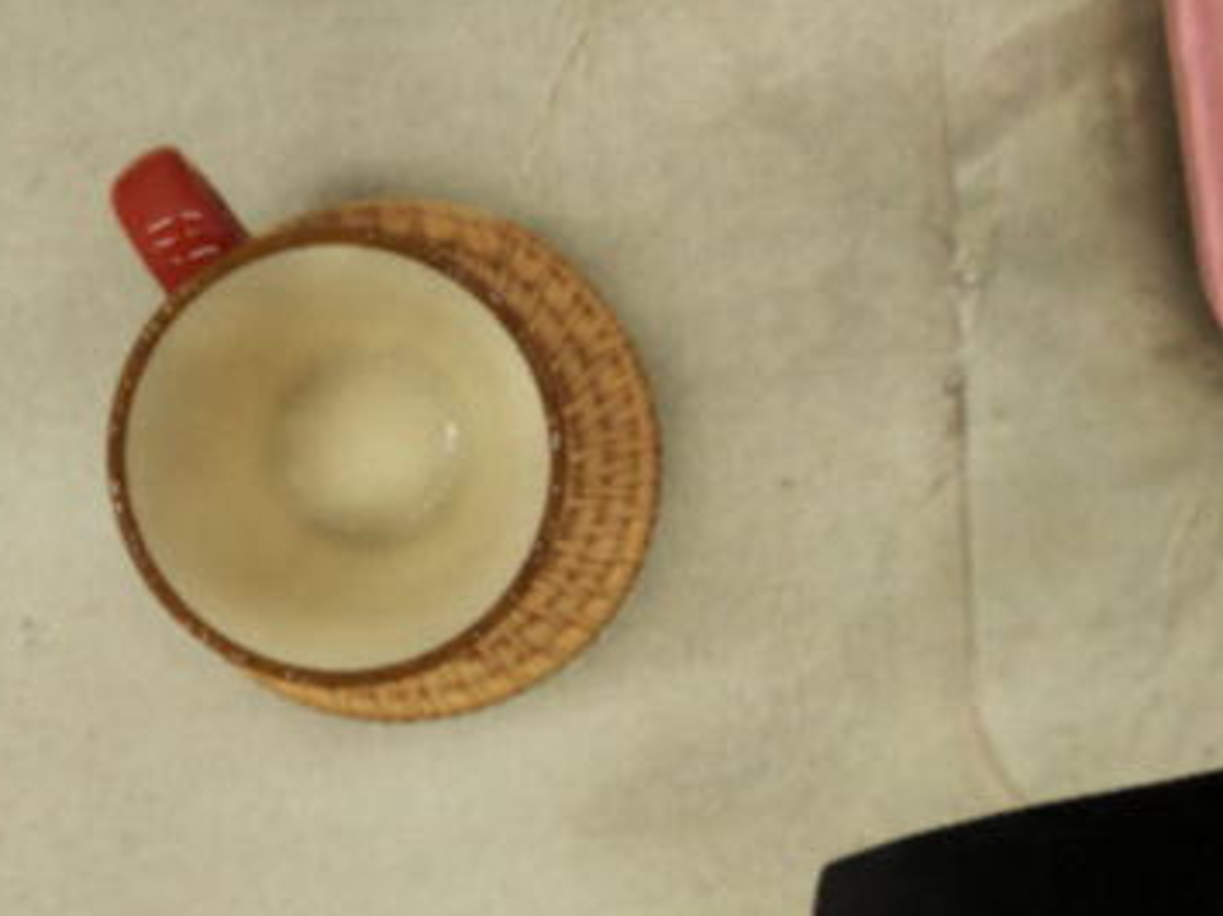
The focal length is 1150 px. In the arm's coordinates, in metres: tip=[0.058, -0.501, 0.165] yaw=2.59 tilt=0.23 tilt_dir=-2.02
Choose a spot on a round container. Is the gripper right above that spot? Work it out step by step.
Round container: at (384, 394)
Going straight down, the gripper lands at: (437, 607)
Gap right in the picture: about -0.009 m
Gap up in the picture: about 0.041 m
Picture right, in the arm's axes = (cos(yaw), sin(yaw)) = (cos(2.59), sin(2.59)) = (-0.852, 0.524)
Picture up, in the arm's axes = (-sin(yaw), cos(yaw)) = (-0.524, -0.852)
Move = gap right * picture right + gap up * picture up = -0.009 * (-0.852, 0.524) + 0.041 * (-0.524, -0.852) = (-0.014, -0.040) m
New position = tip + move = (0.058, -0.501) + (-0.014, -0.040) = (0.044, -0.541) m
Distance to move = sqrt((-0.014)^2 + (-0.040)^2) = 0.042 m
Lined up (within 0.02 m)? 0.042 >= 0.02, so no
